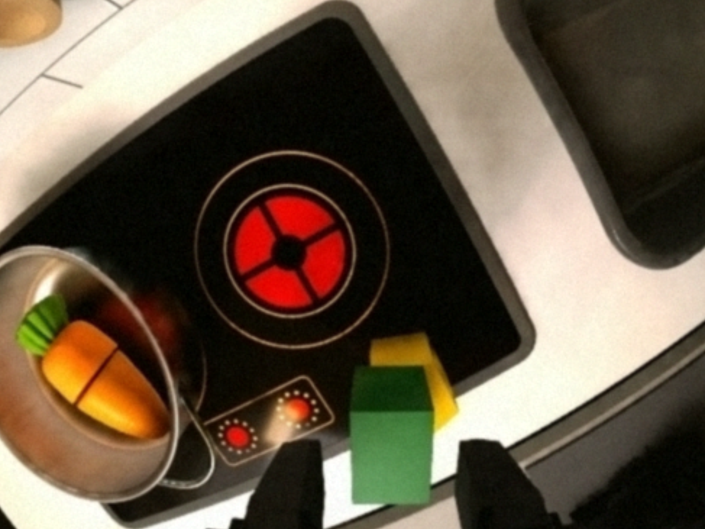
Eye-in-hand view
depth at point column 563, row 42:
25 cm.
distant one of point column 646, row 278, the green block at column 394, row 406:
Point column 646, row 278.
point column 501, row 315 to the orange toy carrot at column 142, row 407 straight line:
17 cm.
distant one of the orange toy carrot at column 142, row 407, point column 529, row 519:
The orange toy carrot at column 142, row 407.
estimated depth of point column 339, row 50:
20 cm.
